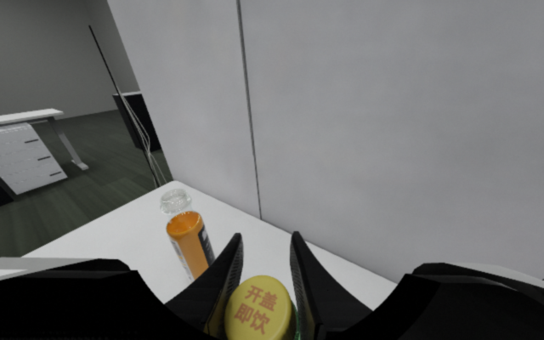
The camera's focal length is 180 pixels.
how much further does the gripper need to advance to be level with the orange juice bottle located at column 180, row 211
Report lengths in cm. Round it.
Answer:
Roughly 11 centimeters.
how much further does the gripper need to advance to be level with the spot at pixel column 236, row 84
Report lengths in cm. Round it.
Answer:
Roughly 24 centimeters.
how much further does the gripper need to advance to be level with the spot at pixel column 175, row 47
Report lengths in cm. Round it.
Answer:
Roughly 32 centimeters.
how much further does the gripper need to advance to be level with the spot at pixel column 286, row 107
Report lengths in cm. Round it.
Answer:
Roughly 20 centimeters.
What's the vertical misalignment between the gripper heading and the spot at pixel column 175, row 47, seen in the wrist cam (cm)? Round it.
Answer:
Nudge it 21 centimeters up.
In end-effector terms, how much left/right and up/down until the tool tip points at the spot at pixel column 286, row 107 (cm)? Round it.
Answer:
I'd say 3 centimeters right and 9 centimeters up.
In this wrist-cam shot, is the orange juice bottle located at column 180, row 211 on the left or the right side of the fingers?
Answer:
Left, I think.
